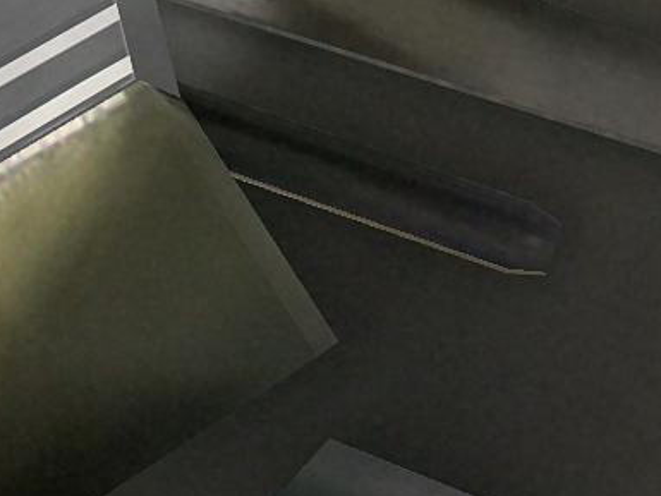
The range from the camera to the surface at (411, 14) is 3.9 inches.
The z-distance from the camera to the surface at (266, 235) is 3.9 inches.
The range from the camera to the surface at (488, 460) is 4.3 inches.
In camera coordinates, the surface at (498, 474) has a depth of 4.3 inches.
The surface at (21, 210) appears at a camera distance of 3.8 inches.
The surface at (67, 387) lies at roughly 3.7 inches from the camera.
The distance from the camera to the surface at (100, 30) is 3.6 inches.
